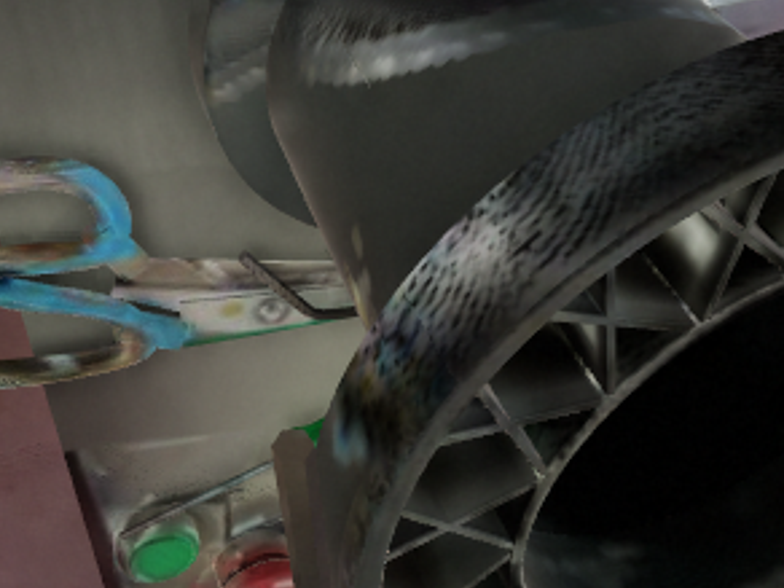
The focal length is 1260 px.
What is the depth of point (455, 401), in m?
0.179
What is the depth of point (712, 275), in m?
0.186
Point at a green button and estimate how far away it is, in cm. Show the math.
Position in the image: (175, 557)
Edges: (129, 569), (192, 548)
Apparent size = sqrt((192 - 129)^2 + (569 - 548)^2) = 66 px
Actual size: about 2.3 cm
Distance = focal length * actual size / apparent size = 1260 * 2.3 / 66 = 43.9 cm
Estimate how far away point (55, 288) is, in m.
0.360
